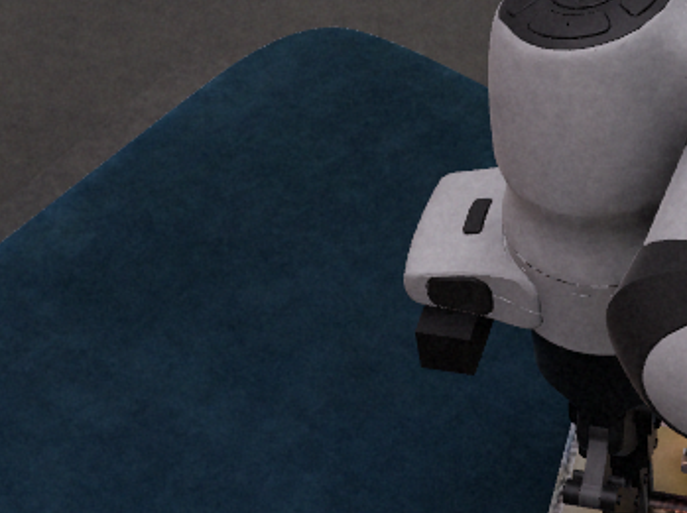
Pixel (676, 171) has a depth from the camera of 90.9 cm.
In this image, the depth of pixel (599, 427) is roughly 105.3 cm.
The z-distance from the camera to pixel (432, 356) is 103.5 cm.
